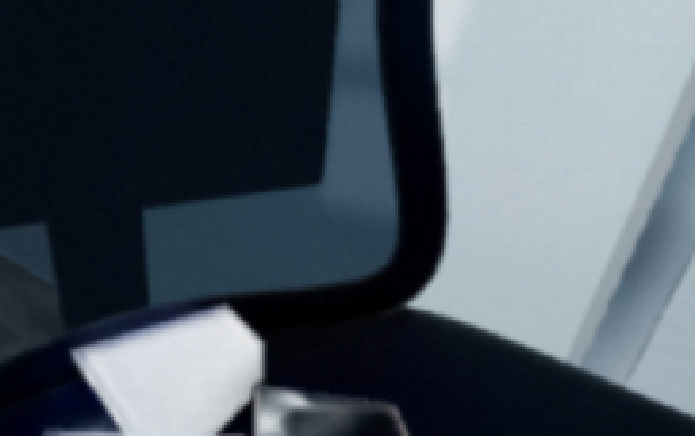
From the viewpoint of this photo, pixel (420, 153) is 42.4cm away.
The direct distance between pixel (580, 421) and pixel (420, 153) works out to 20.7cm.
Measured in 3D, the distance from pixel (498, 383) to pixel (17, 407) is 31.1cm.
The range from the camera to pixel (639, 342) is 60.3cm.
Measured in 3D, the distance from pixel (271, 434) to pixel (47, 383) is 15.1cm.
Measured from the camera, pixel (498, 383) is 36.3cm away.
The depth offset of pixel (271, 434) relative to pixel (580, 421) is -9.8cm.
